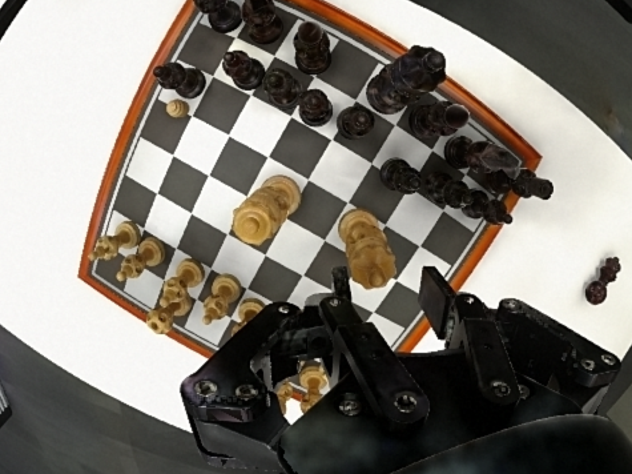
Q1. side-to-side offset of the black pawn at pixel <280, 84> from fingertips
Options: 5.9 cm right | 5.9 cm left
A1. 5.9 cm left

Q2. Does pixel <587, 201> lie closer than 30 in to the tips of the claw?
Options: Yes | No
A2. Yes

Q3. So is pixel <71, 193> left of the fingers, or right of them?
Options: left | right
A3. left

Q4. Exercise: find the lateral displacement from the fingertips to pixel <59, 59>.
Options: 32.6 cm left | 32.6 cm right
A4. 32.6 cm left

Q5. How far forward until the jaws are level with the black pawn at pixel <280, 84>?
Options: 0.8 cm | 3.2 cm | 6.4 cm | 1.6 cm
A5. 6.4 cm

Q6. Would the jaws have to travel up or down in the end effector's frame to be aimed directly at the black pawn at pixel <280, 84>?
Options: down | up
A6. up

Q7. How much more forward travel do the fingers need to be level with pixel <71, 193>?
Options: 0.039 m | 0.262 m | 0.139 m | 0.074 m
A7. 0.139 m

